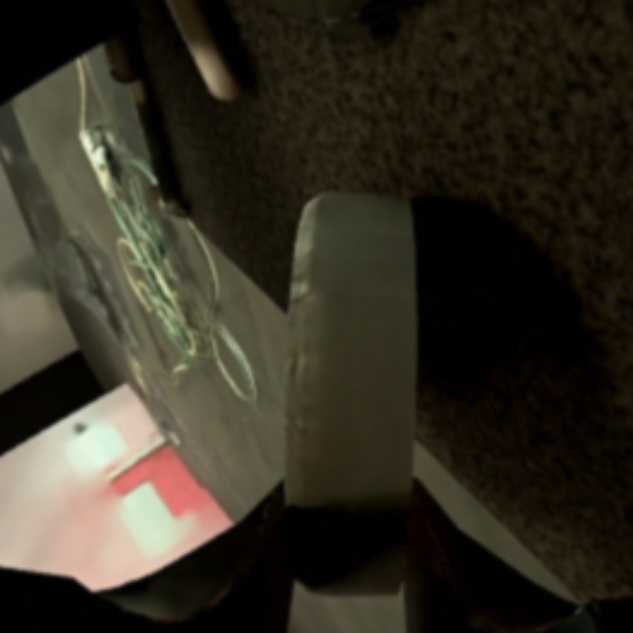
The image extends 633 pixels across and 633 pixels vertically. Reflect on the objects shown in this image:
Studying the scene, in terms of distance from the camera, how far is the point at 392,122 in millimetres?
167

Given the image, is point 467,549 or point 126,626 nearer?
point 126,626

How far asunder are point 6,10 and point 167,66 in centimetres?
8.9

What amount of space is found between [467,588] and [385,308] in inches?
2.16

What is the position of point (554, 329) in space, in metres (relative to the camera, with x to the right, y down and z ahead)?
(0.059, 0.003, 0.151)

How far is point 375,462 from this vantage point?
0.369 feet

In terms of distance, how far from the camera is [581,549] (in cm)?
18.0

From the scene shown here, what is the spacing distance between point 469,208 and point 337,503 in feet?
0.276

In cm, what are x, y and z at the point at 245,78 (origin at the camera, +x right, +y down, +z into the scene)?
(-2.5, -8.5, 21.6)

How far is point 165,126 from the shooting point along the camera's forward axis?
319 mm

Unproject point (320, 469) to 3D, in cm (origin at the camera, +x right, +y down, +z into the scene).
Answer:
(0.1, 2.8, 11.3)

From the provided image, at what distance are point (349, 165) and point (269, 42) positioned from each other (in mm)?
51

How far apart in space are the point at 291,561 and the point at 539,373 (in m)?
0.083

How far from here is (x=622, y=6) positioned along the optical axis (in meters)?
0.095

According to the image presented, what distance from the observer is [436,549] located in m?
0.094

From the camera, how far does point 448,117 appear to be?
149 millimetres

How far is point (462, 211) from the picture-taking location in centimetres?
16.1

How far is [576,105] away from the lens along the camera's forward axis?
0.379 feet

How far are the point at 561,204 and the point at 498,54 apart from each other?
35 millimetres
